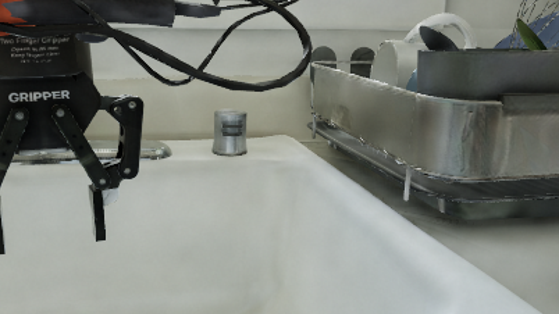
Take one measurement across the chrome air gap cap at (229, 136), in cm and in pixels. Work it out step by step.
Real span ≈ 6.1 cm
Opposite edges: (229, 108), (229, 157)
Span in the image = 157 - 108 = 49 px
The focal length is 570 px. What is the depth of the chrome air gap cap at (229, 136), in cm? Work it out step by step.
Distance = focal length × real span / span in the image = 570 × 6.1 / 49 = 71.0 cm
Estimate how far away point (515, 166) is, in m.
0.452
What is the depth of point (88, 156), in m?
0.391
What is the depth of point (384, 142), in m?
0.533
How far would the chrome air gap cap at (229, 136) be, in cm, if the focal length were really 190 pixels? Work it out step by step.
Distance = focal length × real span / span in the image = 190 × 6.1 / 49 = 23.7 cm
